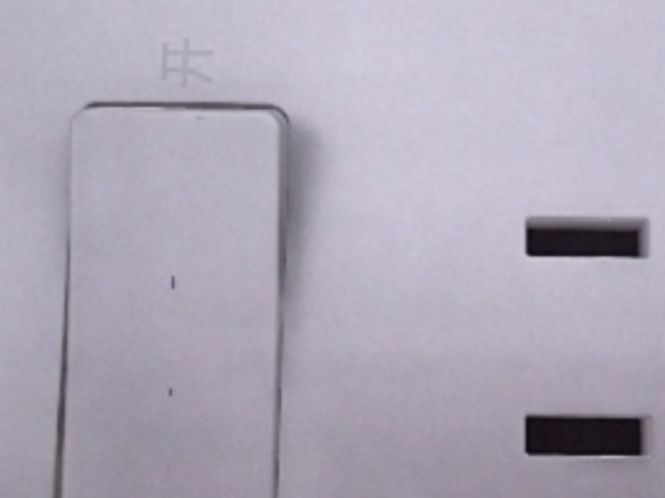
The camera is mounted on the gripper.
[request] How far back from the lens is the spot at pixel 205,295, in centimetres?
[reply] 7.3 centimetres
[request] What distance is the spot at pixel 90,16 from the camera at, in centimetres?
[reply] 7.9 centimetres
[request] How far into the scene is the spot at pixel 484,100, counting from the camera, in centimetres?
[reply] 7.6 centimetres
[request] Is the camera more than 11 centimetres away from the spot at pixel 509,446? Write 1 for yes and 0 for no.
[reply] 0
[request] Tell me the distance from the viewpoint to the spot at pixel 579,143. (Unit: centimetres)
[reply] 7.5 centimetres
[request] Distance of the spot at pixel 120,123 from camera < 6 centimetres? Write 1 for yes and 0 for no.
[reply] 0
